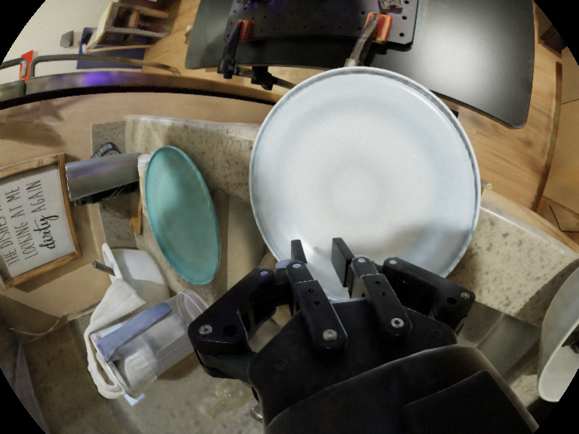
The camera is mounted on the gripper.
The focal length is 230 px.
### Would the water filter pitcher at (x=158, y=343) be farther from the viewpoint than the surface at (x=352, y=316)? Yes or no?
yes

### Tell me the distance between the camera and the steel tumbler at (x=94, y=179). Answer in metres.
0.333

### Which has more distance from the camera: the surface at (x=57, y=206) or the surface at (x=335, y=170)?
surface at (x=57, y=206)

